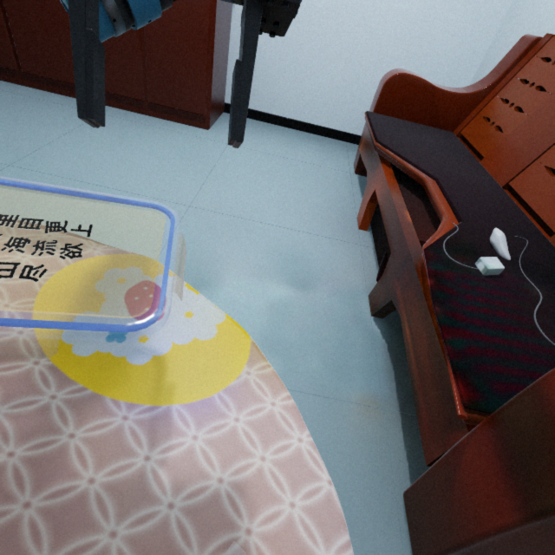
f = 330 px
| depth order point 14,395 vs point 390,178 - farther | Point 390,178 |
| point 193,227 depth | 139cm |
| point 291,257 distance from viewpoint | 137cm |
